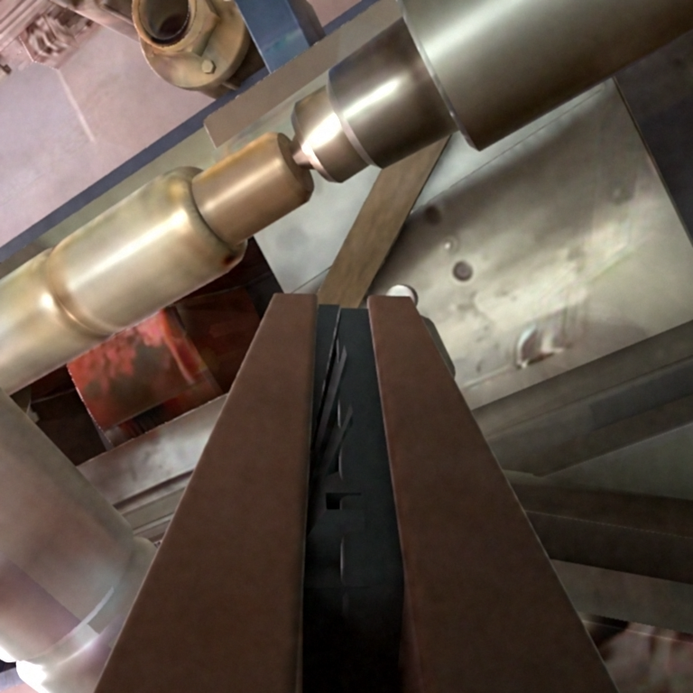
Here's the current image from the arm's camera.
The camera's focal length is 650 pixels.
What's the length of the vector from point (101, 252) to point (99, 503)? In centimeters, please. 15.4 centimeters
Who is nearer to the camera, point (294, 682) or point (101, 252)? point (294, 682)
I'd like the distance from the camera to the metal lathe shaft at pixel (195, 217). In centimeters, please. 19.7 centimeters
Is point (83, 526) nearer the camera than point (40, 267), or is it the reverse? point (83, 526)
Depth of point (21, 321) from the viewer? In centimeters, please. 21.9 centimeters
Estimate the distance between the camera and point (99, 503). In centimeters, please. 6.7 centimeters
please estimate depth for point (176, 261)
In centimeters, please. 20.2 centimeters
